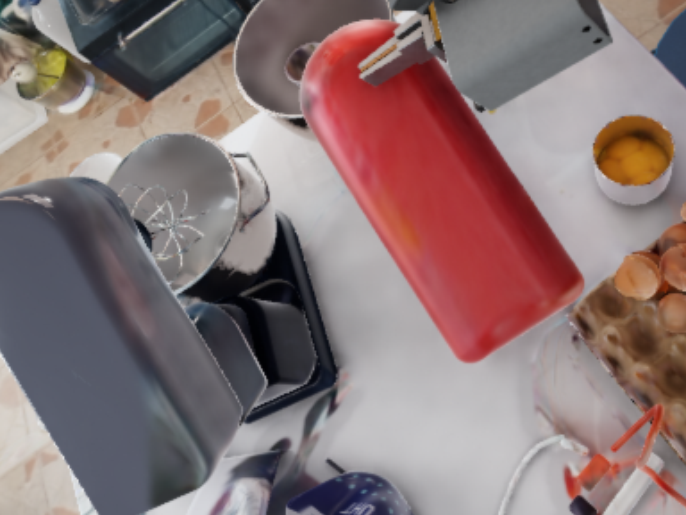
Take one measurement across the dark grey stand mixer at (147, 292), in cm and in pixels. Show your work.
True size ≈ 26.9 cm
Edges: (77, 177), (235, 435)
Size in the image = √((235 − 77)² + (435 − 177)²) = 303 px
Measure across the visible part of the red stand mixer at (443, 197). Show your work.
True size ≈ 27.5 cm
Edges: (336, 30), (528, 330)
Size in the image = √((528 − 336)² + (330 − 30)²) = 356 px
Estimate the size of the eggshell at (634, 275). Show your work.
True size ≈ 4.3 cm
Edges: (619, 268), (658, 287)
Size in the image = √((658 − 619)² + (287 − 268)²) = 43 px
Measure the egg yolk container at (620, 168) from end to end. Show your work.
True size ≈ 10.7 cm
Edges: (633, 114), (633, 203)
Size in the image = 203 − 114 = 89 px
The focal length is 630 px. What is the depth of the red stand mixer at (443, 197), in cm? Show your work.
Depth = focal length × true size / size in the image = 630 × 27.5 / 356 = 48.7 cm
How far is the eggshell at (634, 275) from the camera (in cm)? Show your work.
Depth = focal length × true size / size in the image = 630 × 4.3 / 43 = 63.0 cm
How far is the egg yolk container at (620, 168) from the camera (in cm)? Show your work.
Depth = focal length × true size / size in the image = 630 × 10.7 / 89 = 75.7 cm
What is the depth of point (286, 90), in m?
0.938
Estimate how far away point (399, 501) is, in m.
0.700
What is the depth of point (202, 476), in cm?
50.9
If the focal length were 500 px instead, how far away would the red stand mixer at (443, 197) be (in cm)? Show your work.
Depth = focal length × true size / size in the image = 500 × 27.5 / 356 = 38.6 cm
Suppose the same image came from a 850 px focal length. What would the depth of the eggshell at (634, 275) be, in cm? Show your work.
Depth = focal length × true size / size in the image = 850 × 4.3 / 43 = 85.0 cm
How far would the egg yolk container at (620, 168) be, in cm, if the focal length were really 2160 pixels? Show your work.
Depth = focal length × true size / size in the image = 2160 × 10.7 / 89 = 259.7 cm
